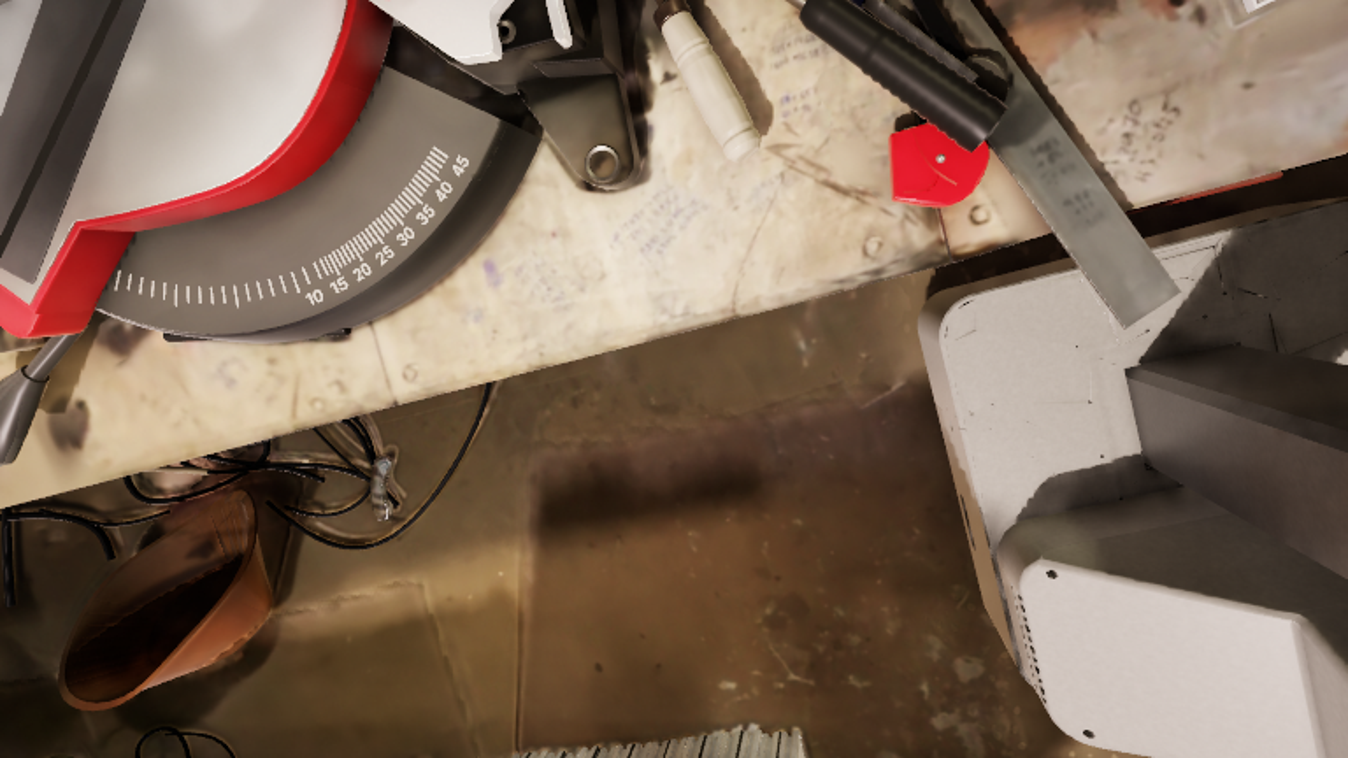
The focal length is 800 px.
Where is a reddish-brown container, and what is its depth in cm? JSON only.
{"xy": [195, 607], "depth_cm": 144.2}
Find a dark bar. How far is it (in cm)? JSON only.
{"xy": [932, 16], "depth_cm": 41.7}
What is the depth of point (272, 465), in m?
1.37
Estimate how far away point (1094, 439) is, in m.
0.93
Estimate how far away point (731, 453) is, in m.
1.25
